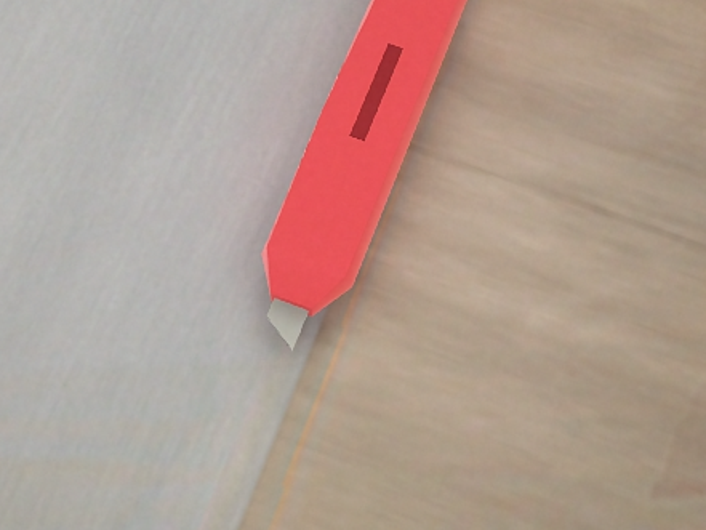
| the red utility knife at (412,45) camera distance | 376 mm |
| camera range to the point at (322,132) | 364 mm |
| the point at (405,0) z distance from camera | 382 mm |
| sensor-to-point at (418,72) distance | 373 mm |
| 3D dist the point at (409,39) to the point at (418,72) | 12 mm |
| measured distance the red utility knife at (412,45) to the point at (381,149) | 38 mm |
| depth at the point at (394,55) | 374 mm |
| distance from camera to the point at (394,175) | 367 mm |
